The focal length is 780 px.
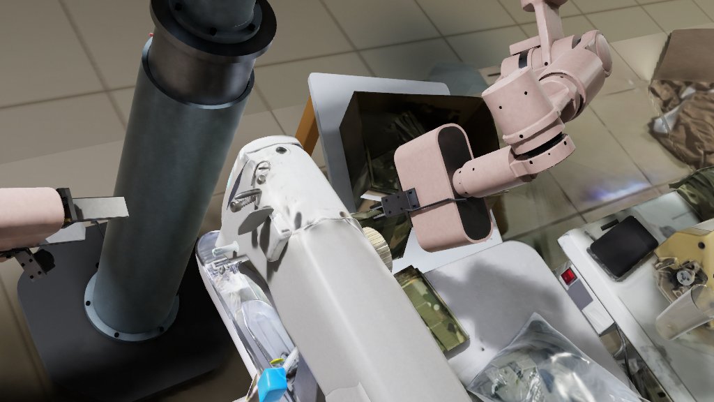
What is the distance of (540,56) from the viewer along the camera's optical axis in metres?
1.061

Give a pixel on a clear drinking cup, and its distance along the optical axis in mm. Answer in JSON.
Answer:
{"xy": [699, 302], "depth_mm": 1300}

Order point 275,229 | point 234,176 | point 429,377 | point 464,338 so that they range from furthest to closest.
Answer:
point 464,338 > point 234,176 > point 275,229 > point 429,377

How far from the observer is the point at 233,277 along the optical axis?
39.25 inches

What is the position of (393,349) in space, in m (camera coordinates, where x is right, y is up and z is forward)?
(0.034, -0.139, 0.729)

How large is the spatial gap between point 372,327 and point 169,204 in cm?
71.6

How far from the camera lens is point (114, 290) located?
1605 mm

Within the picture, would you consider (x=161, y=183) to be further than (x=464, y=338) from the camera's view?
Yes

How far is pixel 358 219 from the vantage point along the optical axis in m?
1.113

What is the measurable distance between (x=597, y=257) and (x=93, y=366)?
42.06 inches

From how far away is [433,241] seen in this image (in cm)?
99.3

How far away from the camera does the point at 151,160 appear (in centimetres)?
127.5

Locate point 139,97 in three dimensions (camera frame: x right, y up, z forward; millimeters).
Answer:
(-340, 162, 1212)

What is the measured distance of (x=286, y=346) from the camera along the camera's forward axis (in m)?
0.957

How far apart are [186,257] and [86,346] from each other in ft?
1.128

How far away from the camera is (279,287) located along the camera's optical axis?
82.2 cm

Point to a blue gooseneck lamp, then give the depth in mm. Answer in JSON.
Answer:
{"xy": [268, 389], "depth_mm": 882}

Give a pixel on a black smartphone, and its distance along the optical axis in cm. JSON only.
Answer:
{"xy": [631, 236], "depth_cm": 142.0}

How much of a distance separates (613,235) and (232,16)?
783mm

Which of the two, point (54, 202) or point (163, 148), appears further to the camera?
point (163, 148)
